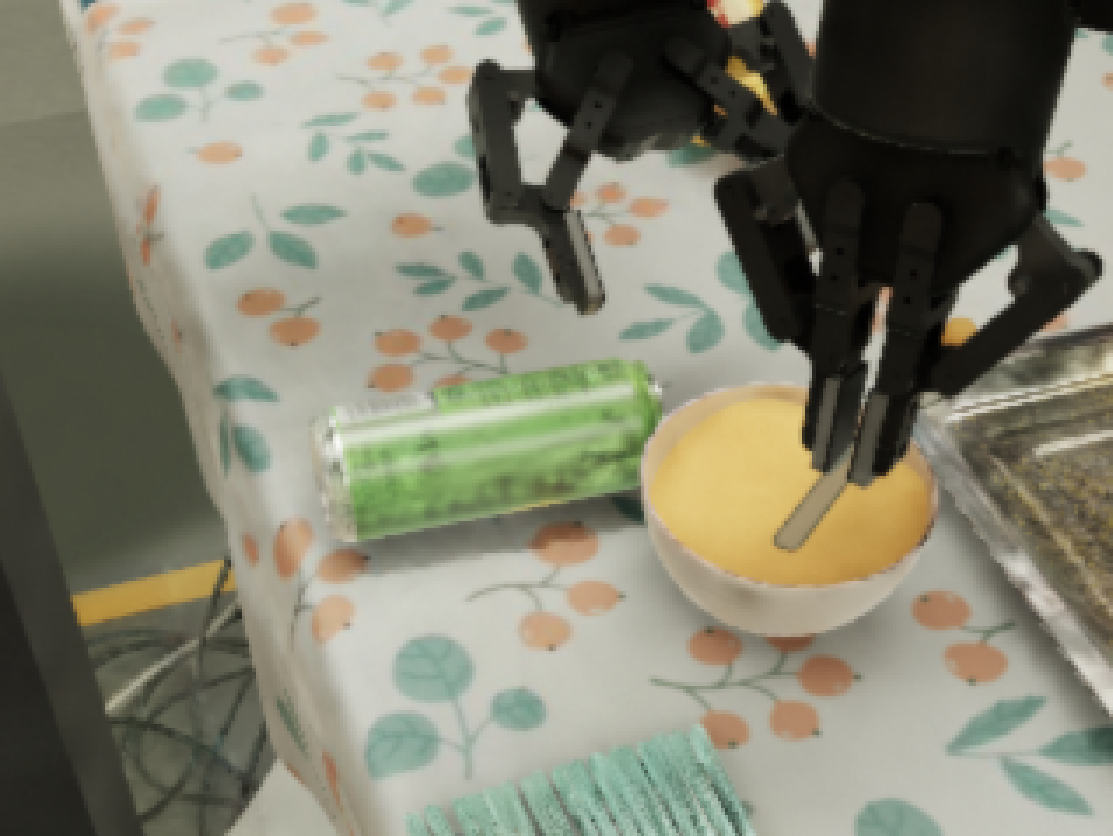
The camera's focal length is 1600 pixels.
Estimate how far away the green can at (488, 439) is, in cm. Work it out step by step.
Actual size ≈ 5.6 cm
Edge pixels: (478, 381), (502, 513)
Apparent size = √((502 − 478)² + (513 − 381)²) = 134 px
Distance = focal length × actual size ÷ apparent size = 1600 × 5.6 ÷ 134 = 66.9 cm
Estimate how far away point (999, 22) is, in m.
0.444
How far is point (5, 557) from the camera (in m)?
0.887
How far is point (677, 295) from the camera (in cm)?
79.7
